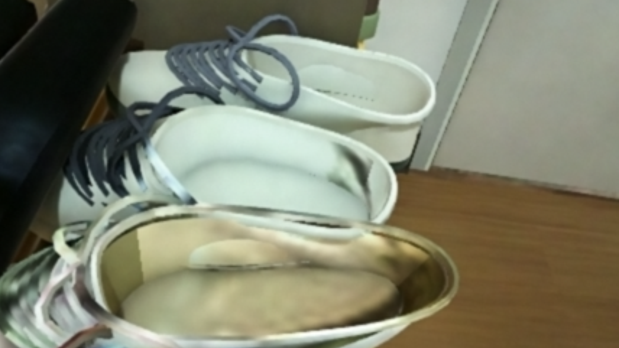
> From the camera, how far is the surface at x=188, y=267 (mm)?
273
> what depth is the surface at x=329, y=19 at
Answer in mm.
388
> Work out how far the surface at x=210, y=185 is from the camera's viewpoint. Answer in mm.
318
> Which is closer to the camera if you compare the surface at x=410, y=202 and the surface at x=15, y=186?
surface at x=15, y=186
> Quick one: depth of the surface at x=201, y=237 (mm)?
259
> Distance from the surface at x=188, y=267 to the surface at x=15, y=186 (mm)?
88
